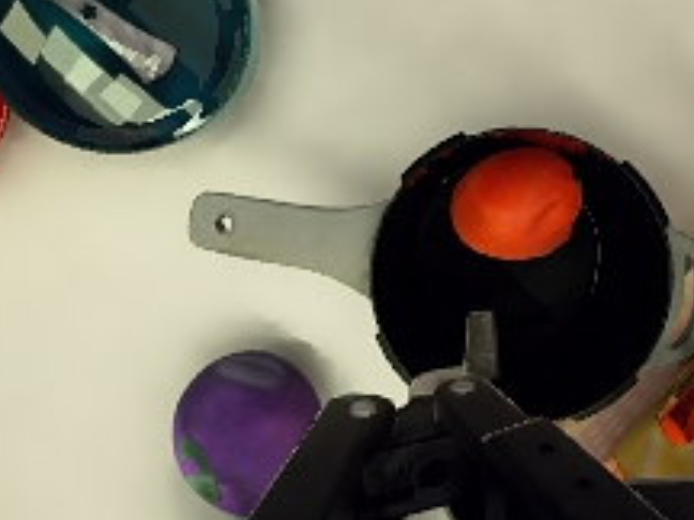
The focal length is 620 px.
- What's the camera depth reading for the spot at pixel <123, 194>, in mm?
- 324 mm
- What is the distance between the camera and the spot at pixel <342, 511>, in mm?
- 96 mm
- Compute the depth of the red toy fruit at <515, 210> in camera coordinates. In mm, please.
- 244 mm
